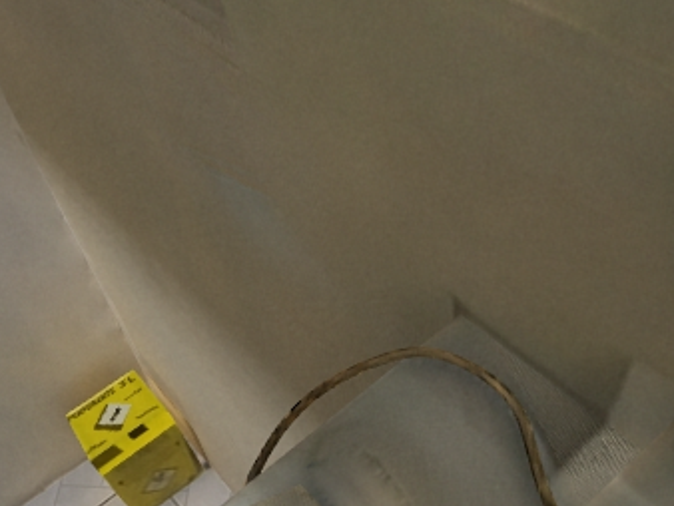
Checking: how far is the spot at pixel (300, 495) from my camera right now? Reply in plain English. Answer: Somewhere near 26.7 centimetres.
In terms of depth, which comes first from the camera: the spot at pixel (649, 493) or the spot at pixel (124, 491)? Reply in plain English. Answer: The spot at pixel (649, 493) is nearer the lens.
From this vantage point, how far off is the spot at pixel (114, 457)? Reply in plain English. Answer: Somewhere near 108.5 centimetres.
